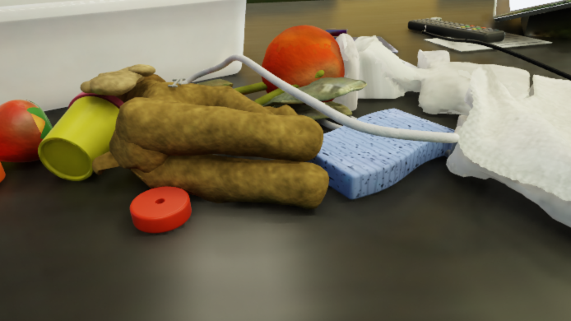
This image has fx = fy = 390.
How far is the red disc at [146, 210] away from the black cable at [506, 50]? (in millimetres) 464 mm
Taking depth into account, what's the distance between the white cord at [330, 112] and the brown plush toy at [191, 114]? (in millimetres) 82 mm
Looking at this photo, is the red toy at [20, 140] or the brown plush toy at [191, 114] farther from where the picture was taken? the red toy
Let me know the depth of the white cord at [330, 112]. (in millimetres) 237 mm
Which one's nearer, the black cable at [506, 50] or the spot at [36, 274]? the spot at [36, 274]
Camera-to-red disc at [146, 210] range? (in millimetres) 220 mm
